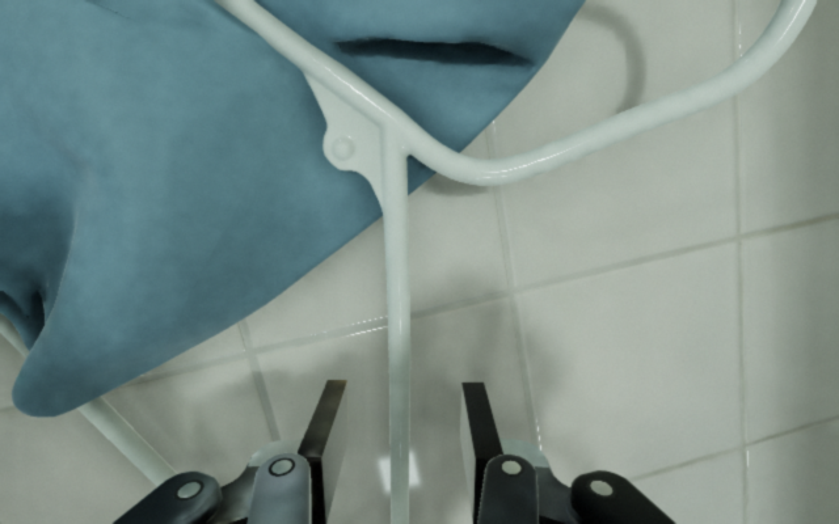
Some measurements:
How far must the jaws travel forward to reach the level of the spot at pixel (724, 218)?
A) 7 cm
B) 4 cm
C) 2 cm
A

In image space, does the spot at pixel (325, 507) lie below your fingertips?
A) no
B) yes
B

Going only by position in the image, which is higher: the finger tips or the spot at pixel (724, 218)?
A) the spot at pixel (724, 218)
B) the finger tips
A

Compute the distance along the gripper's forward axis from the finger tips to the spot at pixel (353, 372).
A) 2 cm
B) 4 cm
B

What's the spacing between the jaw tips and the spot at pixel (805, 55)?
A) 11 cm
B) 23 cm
B

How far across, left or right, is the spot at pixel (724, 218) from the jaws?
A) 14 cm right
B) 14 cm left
A

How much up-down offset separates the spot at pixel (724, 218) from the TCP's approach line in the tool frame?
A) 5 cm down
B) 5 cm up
B

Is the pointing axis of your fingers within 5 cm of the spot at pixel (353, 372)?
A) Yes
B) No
A

